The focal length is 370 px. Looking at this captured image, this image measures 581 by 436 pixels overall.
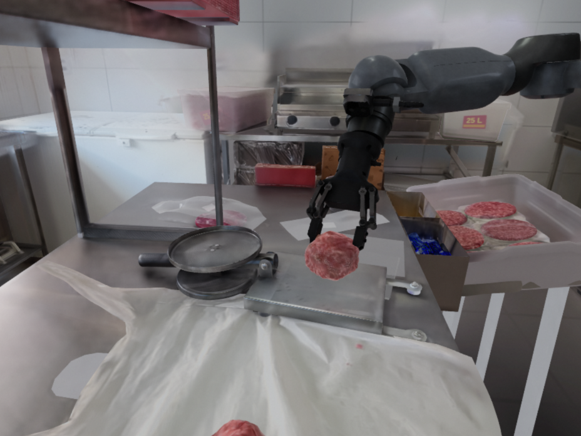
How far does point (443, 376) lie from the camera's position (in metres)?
0.452

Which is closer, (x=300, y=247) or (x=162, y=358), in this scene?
(x=162, y=358)

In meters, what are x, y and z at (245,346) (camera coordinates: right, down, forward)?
(-0.061, 0.172, 0.498)

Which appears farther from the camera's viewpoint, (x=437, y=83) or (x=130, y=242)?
(x=130, y=242)

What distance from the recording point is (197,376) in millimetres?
448

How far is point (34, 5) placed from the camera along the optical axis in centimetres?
25.5

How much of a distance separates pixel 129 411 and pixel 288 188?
2.631 ft

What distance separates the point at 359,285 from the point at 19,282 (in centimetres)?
58.4

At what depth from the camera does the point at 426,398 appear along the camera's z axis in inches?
16.76

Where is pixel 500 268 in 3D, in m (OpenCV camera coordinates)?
(0.494, 0.118, 0.872)

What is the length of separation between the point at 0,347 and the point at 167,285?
0.763 ft

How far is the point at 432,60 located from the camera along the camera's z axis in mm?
609

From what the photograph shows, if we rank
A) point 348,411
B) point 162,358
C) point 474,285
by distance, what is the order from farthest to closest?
point 474,285
point 162,358
point 348,411

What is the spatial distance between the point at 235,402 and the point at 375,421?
153 mm

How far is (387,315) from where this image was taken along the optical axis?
568mm

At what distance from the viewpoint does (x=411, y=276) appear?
0.672m

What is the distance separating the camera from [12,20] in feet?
0.861
